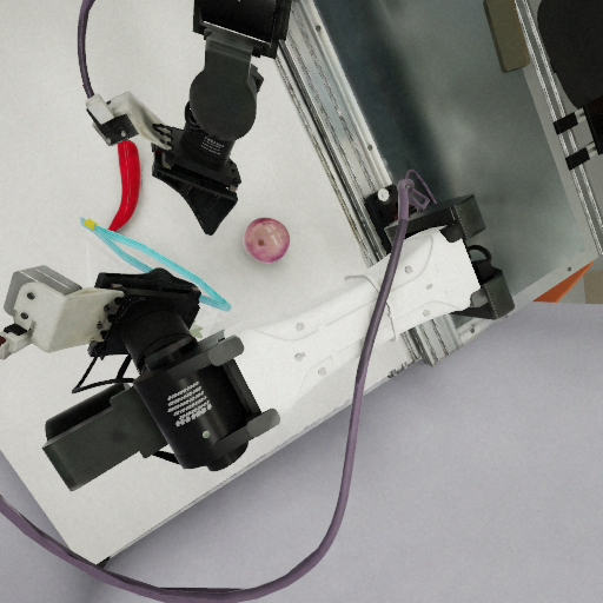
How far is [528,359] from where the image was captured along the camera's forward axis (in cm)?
59.6

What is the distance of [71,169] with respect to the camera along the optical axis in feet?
1.76

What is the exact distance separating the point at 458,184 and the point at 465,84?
219mm

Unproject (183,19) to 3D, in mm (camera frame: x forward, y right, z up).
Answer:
(570, -207, 494)

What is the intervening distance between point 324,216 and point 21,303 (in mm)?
506

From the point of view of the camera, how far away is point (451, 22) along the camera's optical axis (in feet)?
2.30

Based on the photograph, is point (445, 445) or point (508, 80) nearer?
point (445, 445)

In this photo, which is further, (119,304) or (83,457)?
(119,304)

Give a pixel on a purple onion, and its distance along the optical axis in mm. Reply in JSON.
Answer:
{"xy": [262, 231], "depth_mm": 555}

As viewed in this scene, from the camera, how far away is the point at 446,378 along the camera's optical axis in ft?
2.17

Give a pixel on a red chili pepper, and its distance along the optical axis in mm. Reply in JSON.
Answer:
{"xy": [132, 172], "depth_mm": 530}

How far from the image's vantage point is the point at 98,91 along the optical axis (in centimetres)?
54.2

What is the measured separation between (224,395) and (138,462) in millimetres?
498

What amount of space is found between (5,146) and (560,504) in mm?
891

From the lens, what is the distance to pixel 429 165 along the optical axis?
70.1 centimetres

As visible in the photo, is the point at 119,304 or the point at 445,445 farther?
the point at 445,445

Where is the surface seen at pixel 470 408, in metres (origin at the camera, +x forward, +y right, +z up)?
(0.550, 0.286, -0.180)

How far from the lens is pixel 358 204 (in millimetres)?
667

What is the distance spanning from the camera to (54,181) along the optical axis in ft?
1.74
